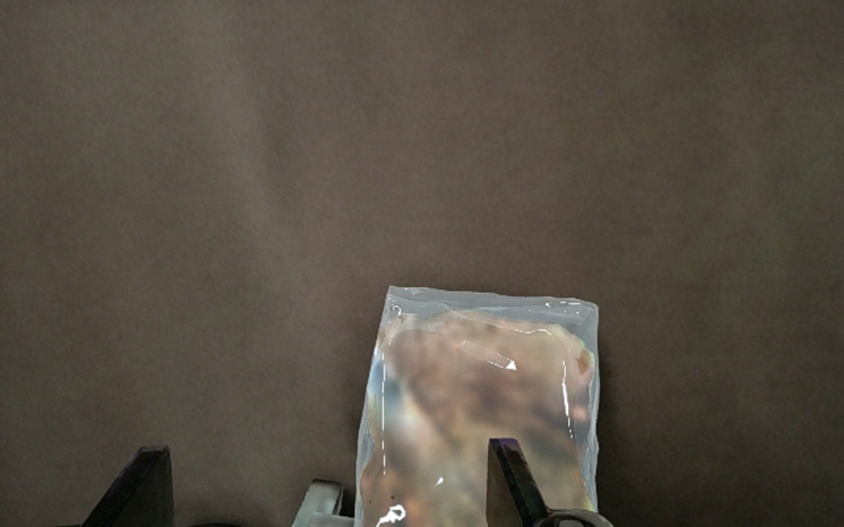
Operator: Report the distance the point at (46, 364) lies ahead of the fingertips along the gripper's heading.
Options: 46mm | 79mm | 239mm | 138mm
Robot: 79mm
Operator: Up or down relative to the camera picture to get the arm pointing at the point at (514, 108)?
Options: up | down
Robot: up
Operator: How far do I need to slide sideways to line up with the point at (514, 108)?
Options: 55mm to the left | 55mm to the right
Robot: 55mm to the right
Operator: Compute the distance from the fingertips to the point at (447, 245).
Options: 79mm | 136mm | 46mm | 27mm
Robot: 79mm
Operator: What's the end-effector-frame vertical offset between the gripper's line and the point at (46, 364)?
Robot: 3mm up
Operator: Determine the axial distance between the fingertips and the point at (514, 108).
Options: 180mm | 89mm | 44mm
Robot: 44mm
Operator: Lateral offset, tool tip to the point at (46, 364)?
Options: 111mm to the left | 111mm to the right
Robot: 111mm to the left
